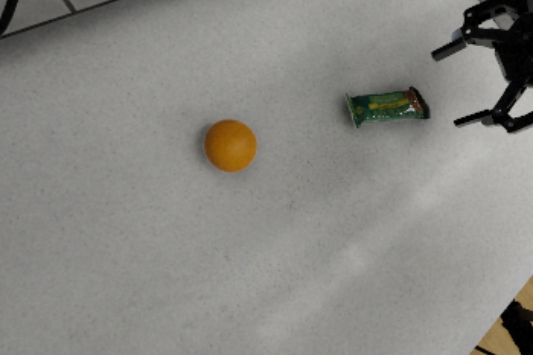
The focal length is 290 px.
In the real world, how wide is the orange fruit?

~5.7 centimetres

Which one's further back, the orange fruit or the green packet?

the green packet

The orange fruit located at column 233, row 151 from the green packet located at column 407, row 108, distance?

~25.3 centimetres

